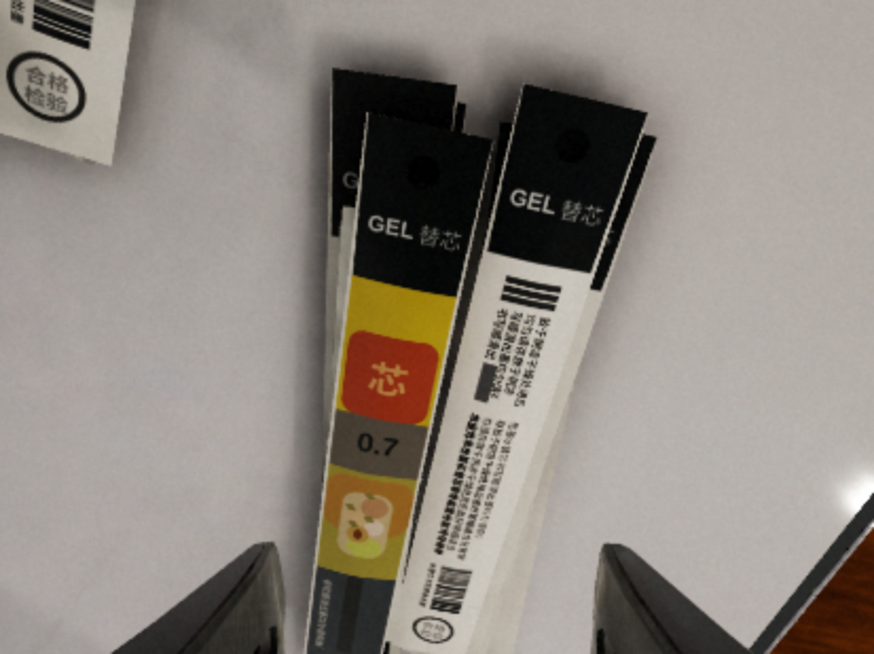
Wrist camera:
The distance from the fingertips to the white refill packet at pixel (506,407) is 7.1 centimetres.
The Euclidean distance from the gripper fingertips to the refill packet at pixel (348,140) is 9.3 centimetres.
In the wrist camera view, aligning the jaws with the yellow black refill packet at pixel (403,316) takes a move of 0.8 centimetres to the left and 1.7 centimetres up.
For the TCP to aim directly at pixel (669,316), the required in-plane correction is 5.8 centimetres to the right and 1.3 centimetres up.
